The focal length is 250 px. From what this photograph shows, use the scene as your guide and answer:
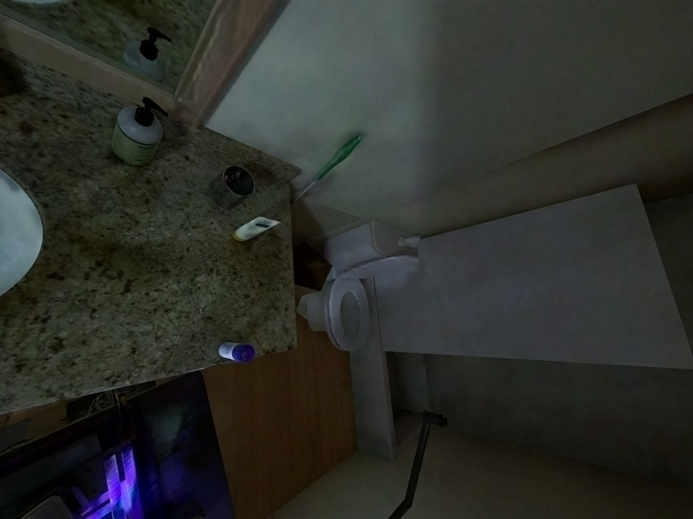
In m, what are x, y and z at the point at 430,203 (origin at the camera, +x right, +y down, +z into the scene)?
(0.408, -0.274, 1.208)

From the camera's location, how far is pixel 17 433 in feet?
2.699

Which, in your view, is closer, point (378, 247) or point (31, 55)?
point (31, 55)

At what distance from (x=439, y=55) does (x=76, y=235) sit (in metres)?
0.763

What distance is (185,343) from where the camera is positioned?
556 millimetres

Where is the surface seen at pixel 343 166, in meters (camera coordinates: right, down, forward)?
(-0.010, -0.309, 0.827)

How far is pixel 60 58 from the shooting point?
0.406 meters

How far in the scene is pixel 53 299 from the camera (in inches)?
16.84

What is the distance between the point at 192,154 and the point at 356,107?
0.434 metres

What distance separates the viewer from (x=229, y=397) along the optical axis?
1.370 meters

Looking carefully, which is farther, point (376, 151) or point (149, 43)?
point (376, 151)

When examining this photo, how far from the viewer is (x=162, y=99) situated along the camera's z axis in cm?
49.7

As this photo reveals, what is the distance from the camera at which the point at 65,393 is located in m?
0.418

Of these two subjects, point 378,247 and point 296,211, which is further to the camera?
point 378,247

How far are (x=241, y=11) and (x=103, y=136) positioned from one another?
0.399 meters

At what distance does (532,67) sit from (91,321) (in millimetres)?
1002

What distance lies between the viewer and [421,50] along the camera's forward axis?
1.527 feet
